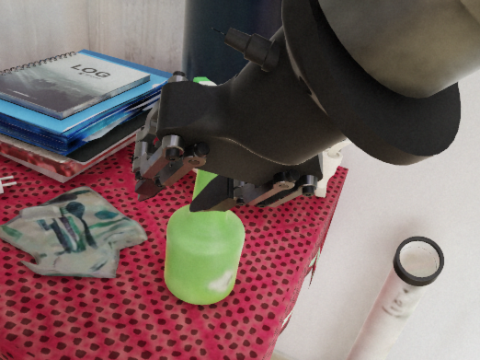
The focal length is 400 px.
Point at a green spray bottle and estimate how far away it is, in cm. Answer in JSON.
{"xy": [199, 245], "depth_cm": 38.3}
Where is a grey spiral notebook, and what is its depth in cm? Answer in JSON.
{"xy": [62, 76], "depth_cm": 66.5}
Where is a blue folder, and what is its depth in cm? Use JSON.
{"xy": [34, 120], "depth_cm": 55.7}
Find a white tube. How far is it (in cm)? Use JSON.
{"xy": [389, 319], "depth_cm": 80.0}
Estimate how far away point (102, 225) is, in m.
0.510
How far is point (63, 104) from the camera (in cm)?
57.9
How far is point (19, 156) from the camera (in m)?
0.578
